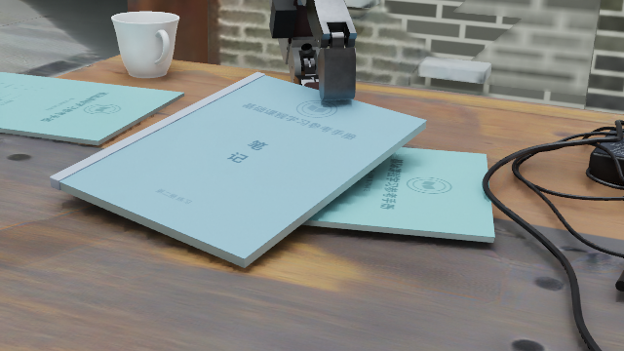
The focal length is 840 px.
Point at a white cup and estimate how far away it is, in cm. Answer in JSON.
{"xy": [148, 49], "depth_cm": 110.2}
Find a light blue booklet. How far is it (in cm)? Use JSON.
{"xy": [257, 131], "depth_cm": 80.1}
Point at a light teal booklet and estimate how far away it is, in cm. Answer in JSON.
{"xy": [24, 98], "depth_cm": 100.4}
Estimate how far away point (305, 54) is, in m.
0.980
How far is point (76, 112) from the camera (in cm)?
95.8
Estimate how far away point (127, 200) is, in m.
0.686
